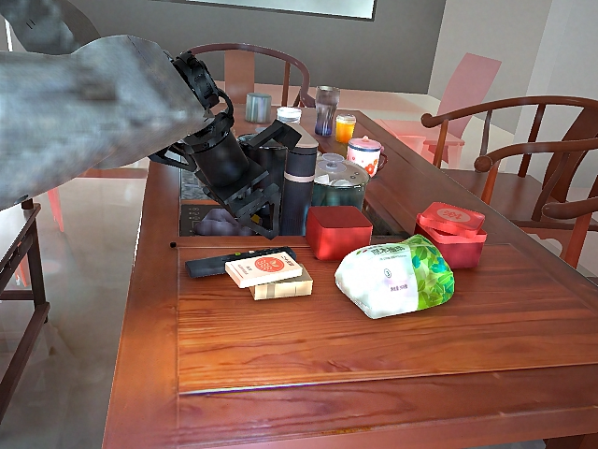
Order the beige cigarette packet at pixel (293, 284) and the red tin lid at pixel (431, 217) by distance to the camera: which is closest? The beige cigarette packet
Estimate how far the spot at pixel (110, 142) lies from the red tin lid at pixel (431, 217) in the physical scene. 59.0 centimetres
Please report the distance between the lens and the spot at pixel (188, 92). 50.5 centimetres
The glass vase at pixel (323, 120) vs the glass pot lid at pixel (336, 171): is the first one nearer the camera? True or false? False
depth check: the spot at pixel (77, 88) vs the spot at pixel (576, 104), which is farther The spot at pixel (576, 104)
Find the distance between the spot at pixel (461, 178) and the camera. 215.5 centimetres
